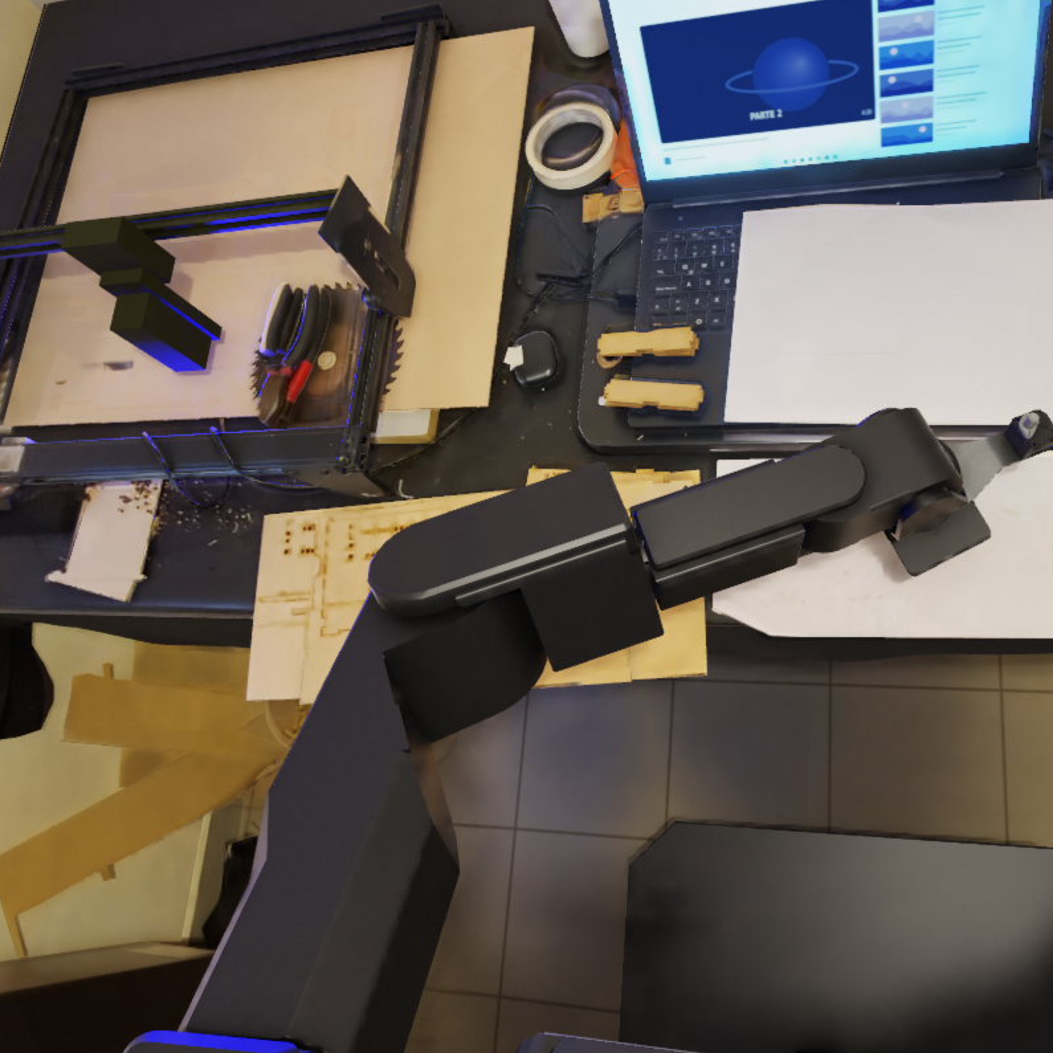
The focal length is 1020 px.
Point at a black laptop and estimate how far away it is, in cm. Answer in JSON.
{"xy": [892, 61], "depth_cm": 86.1}
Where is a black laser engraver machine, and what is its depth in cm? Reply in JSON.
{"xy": [384, 278], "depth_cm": 101.0}
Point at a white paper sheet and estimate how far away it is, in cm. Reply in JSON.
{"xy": [811, 297], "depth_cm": 93.0}
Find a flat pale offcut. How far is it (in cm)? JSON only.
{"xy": [113, 559], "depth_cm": 109.5}
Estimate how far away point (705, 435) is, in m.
0.935
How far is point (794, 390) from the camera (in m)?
0.908
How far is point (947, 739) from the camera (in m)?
1.564
